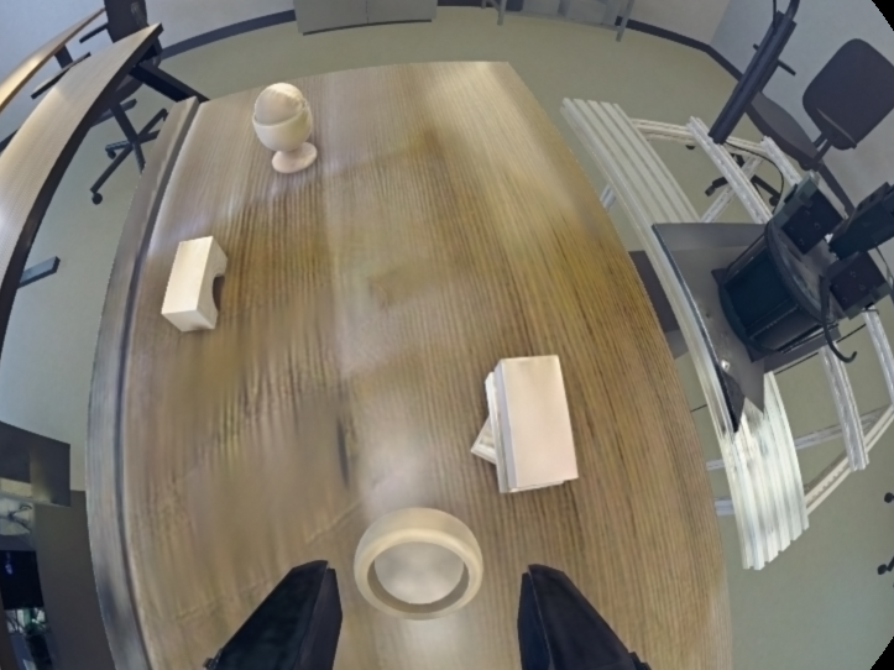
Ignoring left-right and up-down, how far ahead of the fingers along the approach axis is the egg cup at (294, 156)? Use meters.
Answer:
0.216 meters
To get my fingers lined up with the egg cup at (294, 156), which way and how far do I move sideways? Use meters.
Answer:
0.118 meters left
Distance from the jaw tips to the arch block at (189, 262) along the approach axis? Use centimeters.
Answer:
14.1 centimeters
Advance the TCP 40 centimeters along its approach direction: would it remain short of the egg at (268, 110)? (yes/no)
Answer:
no
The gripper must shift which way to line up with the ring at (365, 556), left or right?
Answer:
left
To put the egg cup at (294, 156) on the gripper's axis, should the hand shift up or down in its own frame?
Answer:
up
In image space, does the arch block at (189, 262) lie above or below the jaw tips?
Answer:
above
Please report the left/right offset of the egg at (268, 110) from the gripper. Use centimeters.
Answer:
12.3 centimeters left
